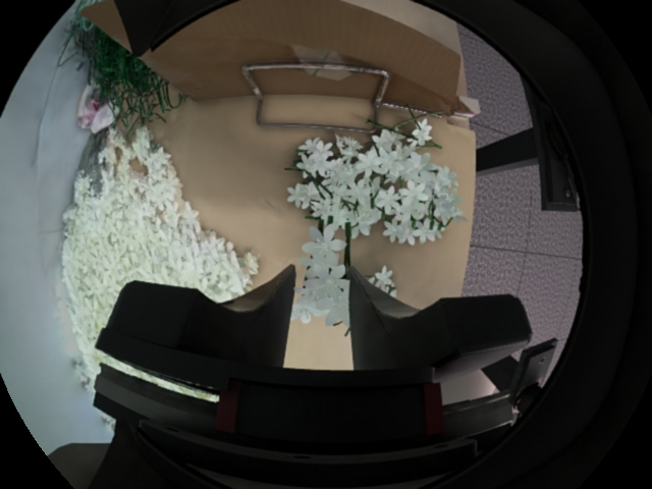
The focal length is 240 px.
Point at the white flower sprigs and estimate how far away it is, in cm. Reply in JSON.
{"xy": [338, 306], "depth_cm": 14.0}
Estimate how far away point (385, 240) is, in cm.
27.4
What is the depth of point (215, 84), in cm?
21.0
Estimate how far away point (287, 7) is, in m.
0.104
